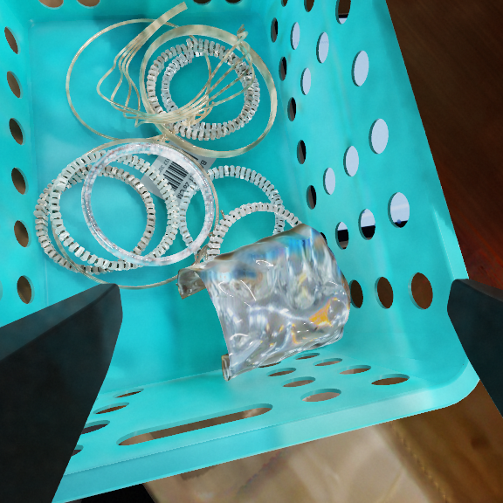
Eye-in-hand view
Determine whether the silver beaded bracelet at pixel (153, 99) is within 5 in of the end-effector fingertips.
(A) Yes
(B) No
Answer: (B) No
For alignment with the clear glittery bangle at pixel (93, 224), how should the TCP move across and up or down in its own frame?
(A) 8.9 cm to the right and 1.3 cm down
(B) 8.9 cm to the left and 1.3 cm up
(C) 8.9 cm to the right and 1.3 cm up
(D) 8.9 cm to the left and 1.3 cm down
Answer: (D) 8.9 cm to the left and 1.3 cm down
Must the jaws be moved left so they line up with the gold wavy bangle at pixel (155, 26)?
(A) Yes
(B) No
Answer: (A) Yes
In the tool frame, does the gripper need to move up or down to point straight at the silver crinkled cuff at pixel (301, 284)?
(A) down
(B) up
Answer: (A) down
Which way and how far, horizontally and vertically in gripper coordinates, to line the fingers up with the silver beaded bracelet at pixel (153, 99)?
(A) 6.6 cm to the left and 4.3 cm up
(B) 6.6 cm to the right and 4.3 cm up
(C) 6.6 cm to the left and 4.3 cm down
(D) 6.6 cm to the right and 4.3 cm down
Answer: (A) 6.6 cm to the left and 4.3 cm up
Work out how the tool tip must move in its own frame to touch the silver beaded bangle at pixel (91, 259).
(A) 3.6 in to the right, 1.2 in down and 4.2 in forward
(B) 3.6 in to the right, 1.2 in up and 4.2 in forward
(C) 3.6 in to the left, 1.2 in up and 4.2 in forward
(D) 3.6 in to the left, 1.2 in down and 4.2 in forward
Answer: (D) 3.6 in to the left, 1.2 in down and 4.2 in forward
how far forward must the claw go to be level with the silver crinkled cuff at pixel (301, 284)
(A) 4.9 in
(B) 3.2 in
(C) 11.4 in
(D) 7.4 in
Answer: (B) 3.2 in
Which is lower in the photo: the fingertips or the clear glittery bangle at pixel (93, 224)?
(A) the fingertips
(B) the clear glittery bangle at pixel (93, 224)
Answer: (A) the fingertips
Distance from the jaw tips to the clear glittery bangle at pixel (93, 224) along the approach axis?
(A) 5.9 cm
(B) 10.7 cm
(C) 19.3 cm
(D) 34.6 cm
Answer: (B) 10.7 cm
